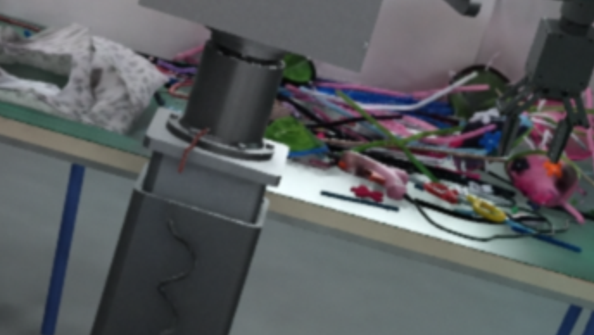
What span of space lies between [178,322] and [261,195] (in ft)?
0.59

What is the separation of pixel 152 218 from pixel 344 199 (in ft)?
1.73

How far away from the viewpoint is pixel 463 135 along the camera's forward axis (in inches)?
169.07

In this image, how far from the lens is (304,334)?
232.71 inches

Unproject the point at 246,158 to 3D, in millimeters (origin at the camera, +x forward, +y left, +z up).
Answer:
(3496, 61, 11)

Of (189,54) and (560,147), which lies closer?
(560,147)

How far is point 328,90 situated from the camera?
4.40 meters

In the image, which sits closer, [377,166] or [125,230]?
[125,230]

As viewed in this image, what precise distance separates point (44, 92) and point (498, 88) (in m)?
0.82

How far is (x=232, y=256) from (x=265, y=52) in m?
0.25

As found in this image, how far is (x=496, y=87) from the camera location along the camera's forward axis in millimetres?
4483

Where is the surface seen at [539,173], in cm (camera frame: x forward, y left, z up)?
(423.9, -35.1, -0.9)

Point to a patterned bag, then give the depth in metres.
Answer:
(99, 97), 3.998 metres

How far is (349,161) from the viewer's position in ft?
13.44

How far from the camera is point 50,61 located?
13.687 feet

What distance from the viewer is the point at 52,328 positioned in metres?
5.41

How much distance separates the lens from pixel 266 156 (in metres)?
3.52

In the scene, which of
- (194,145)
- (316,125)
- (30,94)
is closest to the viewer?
(194,145)
